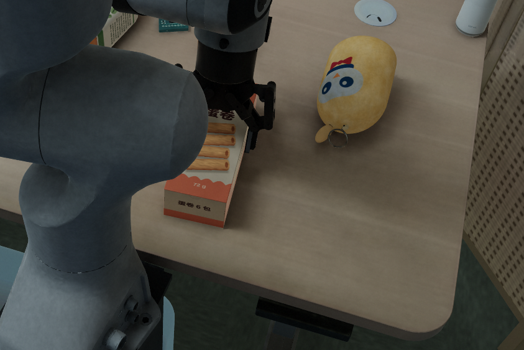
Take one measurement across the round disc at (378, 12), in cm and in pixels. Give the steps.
Real size ≈ 7.4 cm
Edges: (354, 7), (396, 17)
Size in the image = √((396 - 354)² + (17 - 7)²) = 43 px
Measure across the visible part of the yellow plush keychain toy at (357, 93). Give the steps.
Real size ≈ 10.0 cm
Edges: (320, 83), (387, 101)
Size in the image = √((387 - 320)² + (101 - 83)²) = 69 px
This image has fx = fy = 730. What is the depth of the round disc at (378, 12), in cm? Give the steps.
Distance = focal length · real size / size in the image = 730 · 7.4 / 43 = 125.6 cm
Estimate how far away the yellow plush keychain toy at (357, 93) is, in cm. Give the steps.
Distance = focal length · real size / size in the image = 730 · 10.0 / 69 = 105.8 cm
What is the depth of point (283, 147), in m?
1.064
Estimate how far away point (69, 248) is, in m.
0.716
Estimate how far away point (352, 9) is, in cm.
126.5
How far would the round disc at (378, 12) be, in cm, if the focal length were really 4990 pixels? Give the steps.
Distance = focal length · real size / size in the image = 4990 · 7.4 / 43 = 858.7 cm
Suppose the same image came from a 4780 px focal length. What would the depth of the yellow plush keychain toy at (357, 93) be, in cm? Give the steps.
Distance = focal length · real size / size in the image = 4780 · 10.0 / 69 = 692.8 cm
